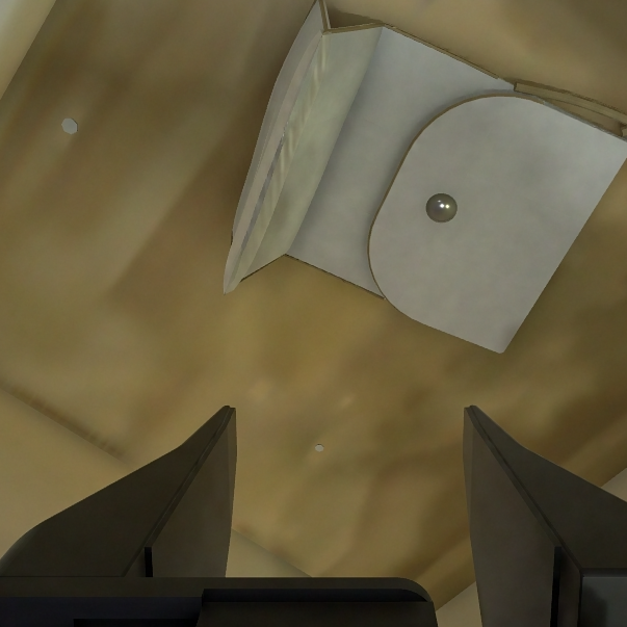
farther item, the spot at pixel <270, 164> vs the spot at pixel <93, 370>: the spot at pixel <93, 370>
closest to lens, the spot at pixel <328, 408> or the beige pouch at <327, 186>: the beige pouch at <327, 186>
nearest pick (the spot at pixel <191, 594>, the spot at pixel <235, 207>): the spot at pixel <191, 594>
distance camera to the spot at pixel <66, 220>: 13.2 inches
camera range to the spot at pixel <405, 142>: 11.8 inches
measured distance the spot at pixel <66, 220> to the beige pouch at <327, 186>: 4.0 inches
